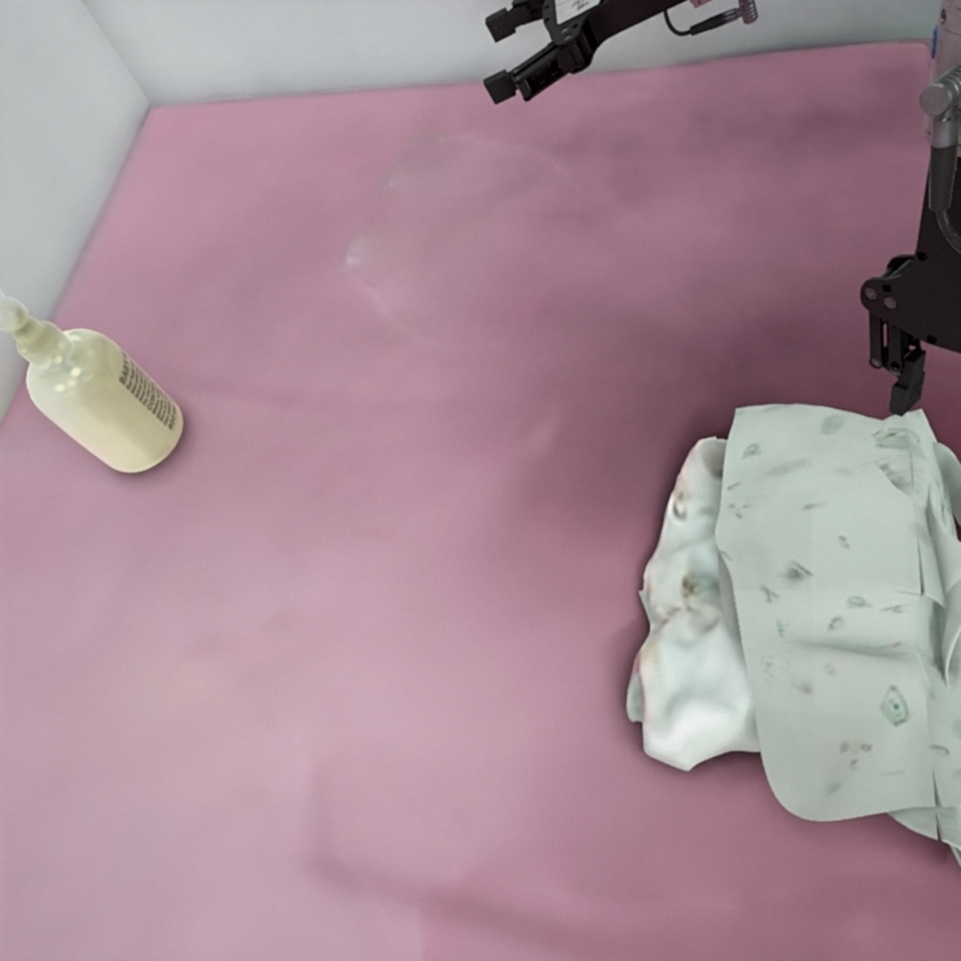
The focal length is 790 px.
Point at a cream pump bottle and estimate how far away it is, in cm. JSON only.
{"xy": [130, 423], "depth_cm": 60.7}
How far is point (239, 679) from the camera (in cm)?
55.0
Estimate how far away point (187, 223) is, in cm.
79.6
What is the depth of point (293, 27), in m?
0.787
